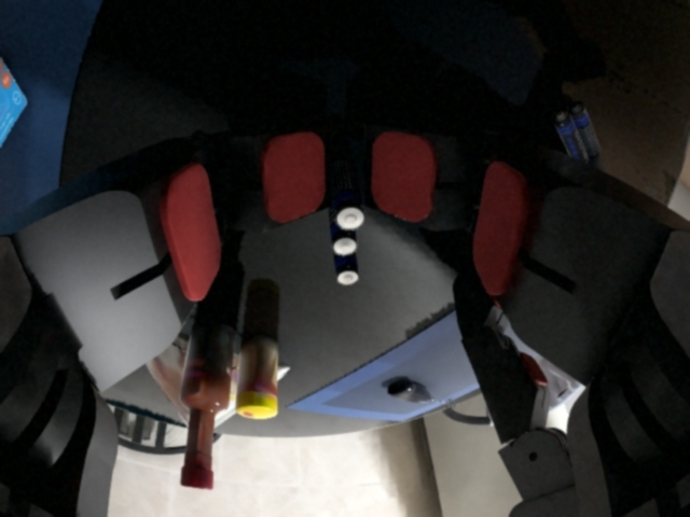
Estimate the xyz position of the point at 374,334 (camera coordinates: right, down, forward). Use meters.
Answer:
(0.032, 0.082, 0.326)

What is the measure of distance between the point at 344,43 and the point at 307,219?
0.115m

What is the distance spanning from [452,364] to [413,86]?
0.384 meters

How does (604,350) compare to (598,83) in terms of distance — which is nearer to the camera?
(604,350)

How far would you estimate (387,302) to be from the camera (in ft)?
0.933

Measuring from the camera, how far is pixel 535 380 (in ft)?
0.546

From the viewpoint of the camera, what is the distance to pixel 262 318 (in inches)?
11.24

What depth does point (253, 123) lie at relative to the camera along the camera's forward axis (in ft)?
0.507

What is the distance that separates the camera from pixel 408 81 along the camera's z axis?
0.145 m

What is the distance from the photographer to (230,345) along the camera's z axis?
0.898 feet

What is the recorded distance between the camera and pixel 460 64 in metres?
0.137

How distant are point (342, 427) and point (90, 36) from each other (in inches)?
29.21

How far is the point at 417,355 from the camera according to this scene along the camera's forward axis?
14.78 inches

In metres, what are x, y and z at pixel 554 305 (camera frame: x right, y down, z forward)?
(0.047, 0.010, 0.057)

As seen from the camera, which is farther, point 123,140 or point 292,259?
point 292,259

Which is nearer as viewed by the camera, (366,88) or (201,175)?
(201,175)

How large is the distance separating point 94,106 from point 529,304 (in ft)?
0.743
